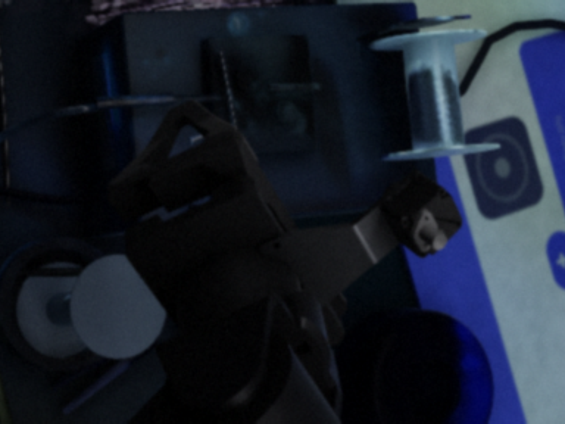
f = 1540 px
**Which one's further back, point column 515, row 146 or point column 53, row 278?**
That's point column 515, row 146.

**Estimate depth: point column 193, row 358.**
It's roughly 62.5cm from the lens.

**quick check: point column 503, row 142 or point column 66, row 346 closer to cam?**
I'd say point column 66, row 346.

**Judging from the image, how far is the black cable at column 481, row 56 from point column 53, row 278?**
About 33.7cm apart.

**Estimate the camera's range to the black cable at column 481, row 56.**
About 104.5cm.

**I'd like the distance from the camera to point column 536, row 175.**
Somewhere near 107.4cm.

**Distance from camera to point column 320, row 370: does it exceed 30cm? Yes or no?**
yes

